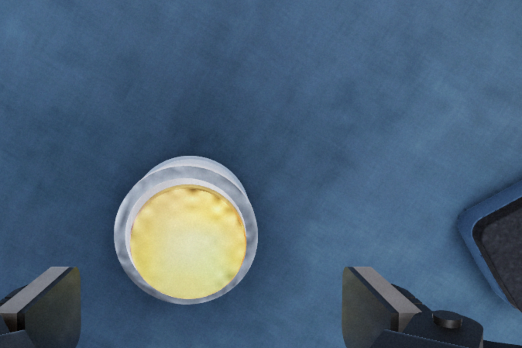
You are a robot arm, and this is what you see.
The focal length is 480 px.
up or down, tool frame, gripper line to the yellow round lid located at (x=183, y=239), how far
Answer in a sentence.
In the wrist camera image, the vertical offset of the yellow round lid located at (x=183, y=239) from the gripper's pointing line is 0.4 cm up.

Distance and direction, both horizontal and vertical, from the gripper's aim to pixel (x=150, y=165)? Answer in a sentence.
To center pixel (x=150, y=165) on the tool axis, the gripper moves 3.2 cm to the left and 3.1 cm up.

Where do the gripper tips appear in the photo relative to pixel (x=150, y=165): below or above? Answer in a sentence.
In the photo, the gripper tips are below pixel (x=150, y=165).

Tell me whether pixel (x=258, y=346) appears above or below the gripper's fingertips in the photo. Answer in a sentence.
In the photo, pixel (x=258, y=346) is below the gripper's fingertips.

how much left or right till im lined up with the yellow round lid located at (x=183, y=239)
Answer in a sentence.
The left/right displacement of the yellow round lid located at (x=183, y=239) relative to the tool tip is 1.2 cm to the left.

